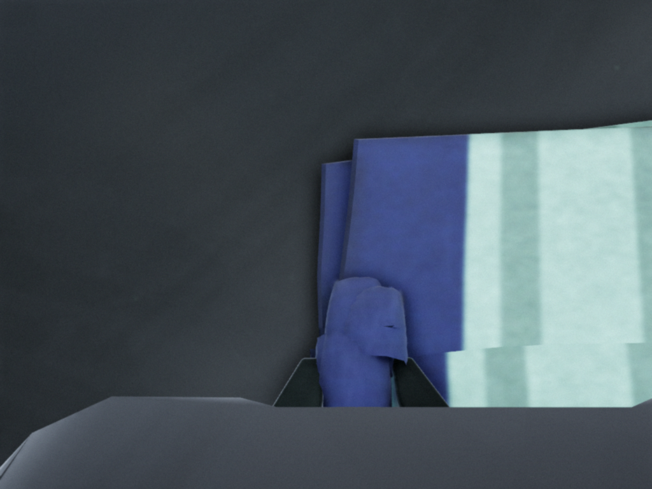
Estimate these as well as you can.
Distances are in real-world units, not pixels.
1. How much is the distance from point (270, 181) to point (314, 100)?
2.3 cm
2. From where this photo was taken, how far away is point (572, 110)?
17.4 cm
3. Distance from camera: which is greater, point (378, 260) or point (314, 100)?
point (314, 100)
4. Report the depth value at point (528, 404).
14.5 cm
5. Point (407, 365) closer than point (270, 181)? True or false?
true
